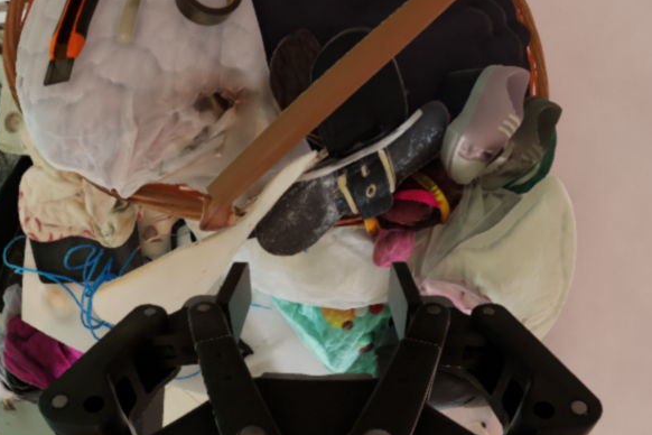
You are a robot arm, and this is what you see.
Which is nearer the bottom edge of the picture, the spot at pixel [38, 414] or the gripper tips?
The spot at pixel [38, 414].
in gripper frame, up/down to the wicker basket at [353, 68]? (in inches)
3.8 inches up.
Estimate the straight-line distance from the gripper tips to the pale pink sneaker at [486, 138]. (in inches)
9.1 inches.
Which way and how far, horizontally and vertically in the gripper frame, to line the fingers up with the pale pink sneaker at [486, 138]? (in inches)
6.3 inches right, then 2.1 inches up.
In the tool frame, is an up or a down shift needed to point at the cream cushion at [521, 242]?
Down.
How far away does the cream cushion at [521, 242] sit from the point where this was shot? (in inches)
11.3 inches.
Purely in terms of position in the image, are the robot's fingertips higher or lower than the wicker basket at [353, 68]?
Lower.
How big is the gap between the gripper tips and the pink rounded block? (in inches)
7.3 inches.
